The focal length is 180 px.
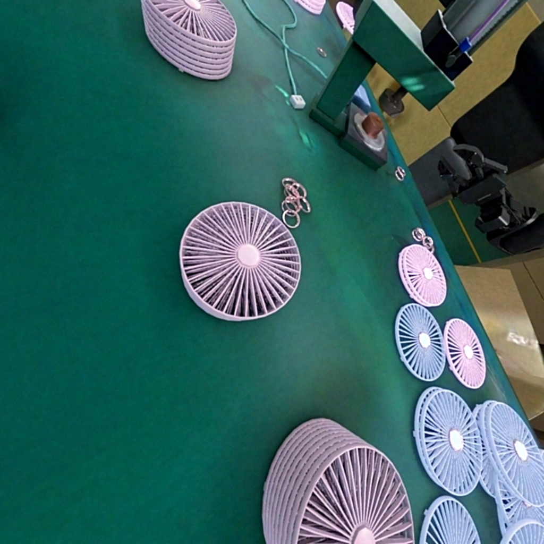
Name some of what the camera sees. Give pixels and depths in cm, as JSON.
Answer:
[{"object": "pink fan grille", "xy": [344, 10], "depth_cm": 49.1}, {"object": "press machine", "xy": [428, 48], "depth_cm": 29.3}, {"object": "pale blue grille", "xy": [456, 438], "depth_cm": 30.1}]

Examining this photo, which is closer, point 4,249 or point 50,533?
point 50,533

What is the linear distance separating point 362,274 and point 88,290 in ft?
1.30

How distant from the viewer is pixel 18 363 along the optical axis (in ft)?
0.52

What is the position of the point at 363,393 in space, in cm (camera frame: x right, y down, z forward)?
(14.1, 18.7, 28.4)

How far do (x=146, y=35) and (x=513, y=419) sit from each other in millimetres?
968

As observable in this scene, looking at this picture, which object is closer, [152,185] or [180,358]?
[180,358]

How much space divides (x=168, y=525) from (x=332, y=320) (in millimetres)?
277

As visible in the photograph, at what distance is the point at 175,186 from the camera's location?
0.832 ft

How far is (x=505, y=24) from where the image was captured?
1243 millimetres

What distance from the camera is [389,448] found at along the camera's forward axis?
0.907ft

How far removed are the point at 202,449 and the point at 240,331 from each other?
4.75 inches

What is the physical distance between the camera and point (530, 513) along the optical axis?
1.024 ft

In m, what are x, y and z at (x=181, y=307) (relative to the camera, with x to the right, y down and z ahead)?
(-0.107, 0.042, 0.217)

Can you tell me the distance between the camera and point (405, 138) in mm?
1874

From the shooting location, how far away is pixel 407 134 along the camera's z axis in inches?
72.79

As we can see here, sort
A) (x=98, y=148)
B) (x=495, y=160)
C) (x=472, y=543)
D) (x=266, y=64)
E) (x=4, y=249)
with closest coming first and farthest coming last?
1. (x=4, y=249)
2. (x=98, y=148)
3. (x=472, y=543)
4. (x=266, y=64)
5. (x=495, y=160)

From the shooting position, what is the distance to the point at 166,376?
0.19 metres
